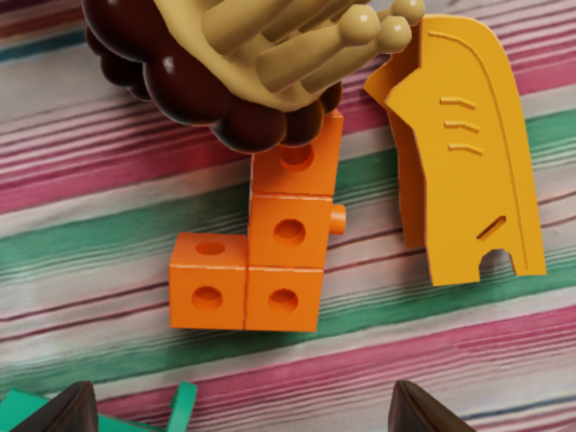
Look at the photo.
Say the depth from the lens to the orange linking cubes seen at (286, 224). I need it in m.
~0.124 m.
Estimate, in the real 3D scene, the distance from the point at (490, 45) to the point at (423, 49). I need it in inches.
~0.6 in.
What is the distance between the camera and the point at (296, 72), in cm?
~7.4 cm.
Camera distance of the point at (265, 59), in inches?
~3.0 in.
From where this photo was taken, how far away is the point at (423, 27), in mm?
~98 mm.
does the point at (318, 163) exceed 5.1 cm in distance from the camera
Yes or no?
Yes.
